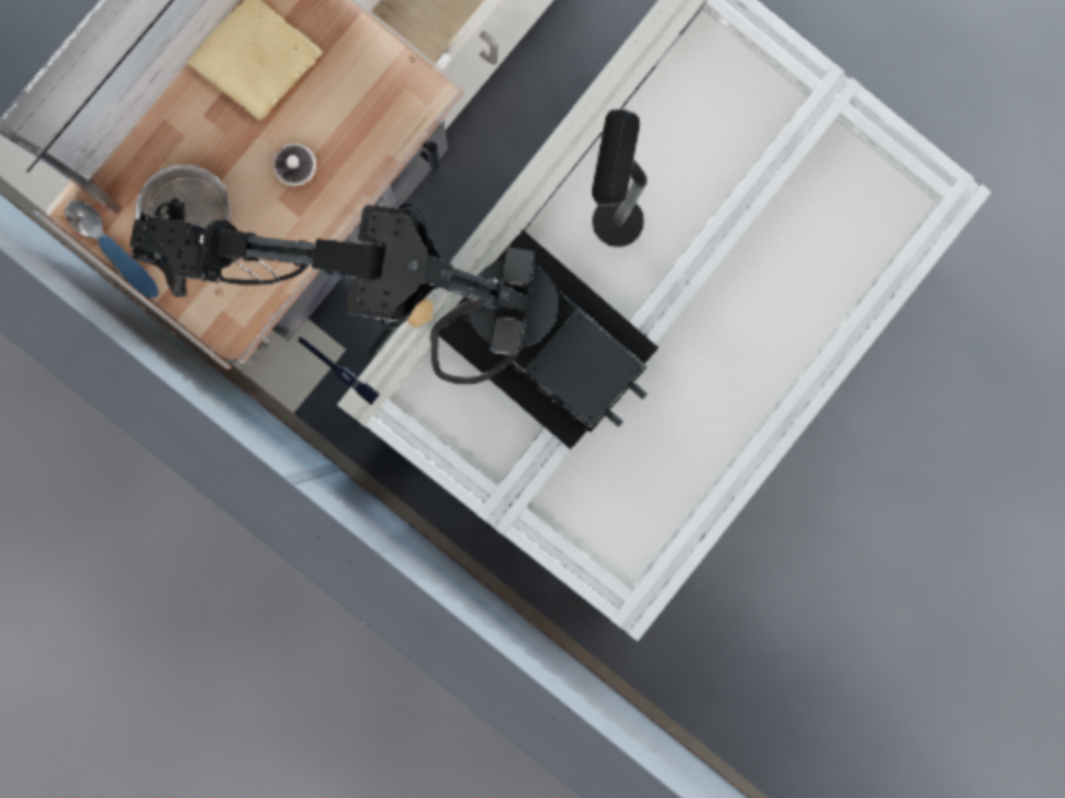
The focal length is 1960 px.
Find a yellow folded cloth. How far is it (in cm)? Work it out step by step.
Position in the image: (258, 67)
Opposite edges: (217, 26), (291, 87)
Size in pixels = √((291 - 217)² + (87 - 26)²) = 96 px
Real size ≈ 10.2 cm
Depth = focal length · real size / size in pixels = 1960 · 10.2 / 96 = 208.2 cm
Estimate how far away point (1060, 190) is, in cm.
277.3
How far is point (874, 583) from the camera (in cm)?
274.5
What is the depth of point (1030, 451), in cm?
276.7
